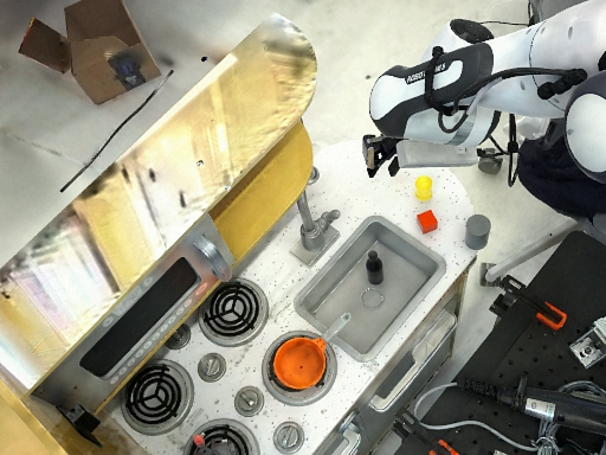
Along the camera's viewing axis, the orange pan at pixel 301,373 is 1.2 metres out.
